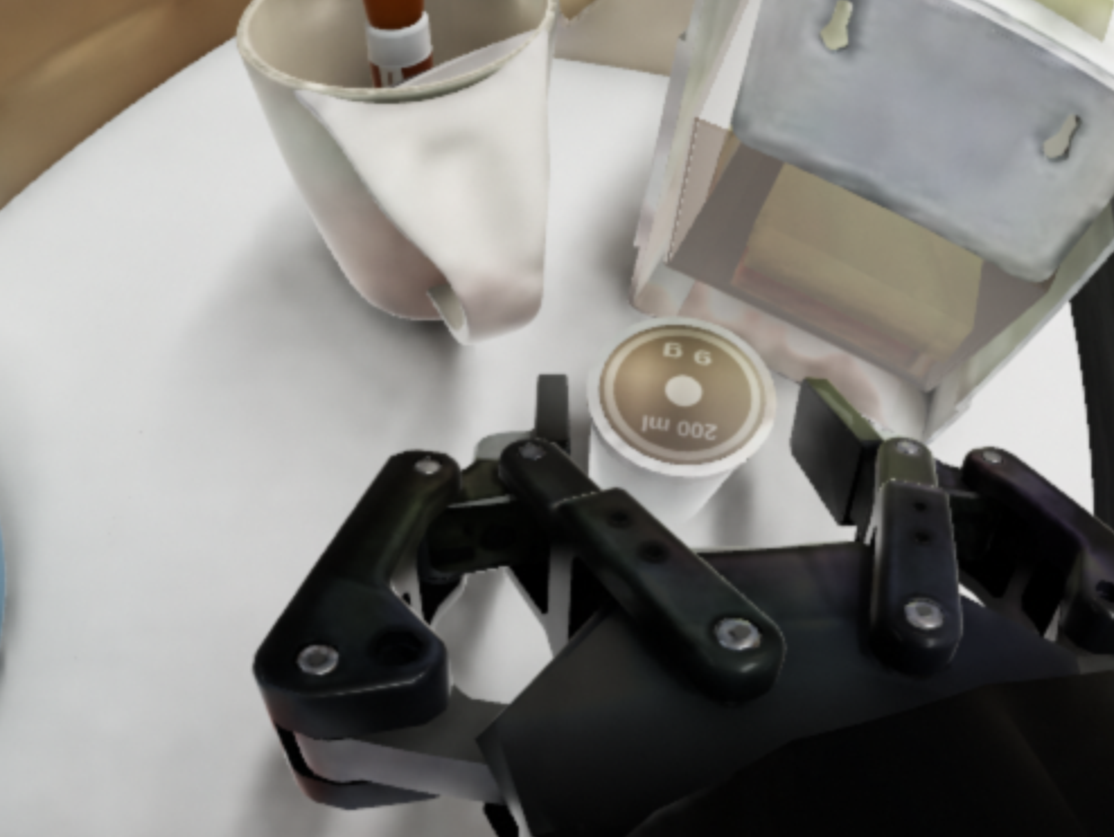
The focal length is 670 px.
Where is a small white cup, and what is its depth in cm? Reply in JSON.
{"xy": [693, 404], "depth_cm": 15.6}
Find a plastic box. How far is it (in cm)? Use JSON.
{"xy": [959, 197], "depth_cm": 12.7}
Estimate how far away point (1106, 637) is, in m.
0.071
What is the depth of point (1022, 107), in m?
0.104
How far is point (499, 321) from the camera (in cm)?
14.7
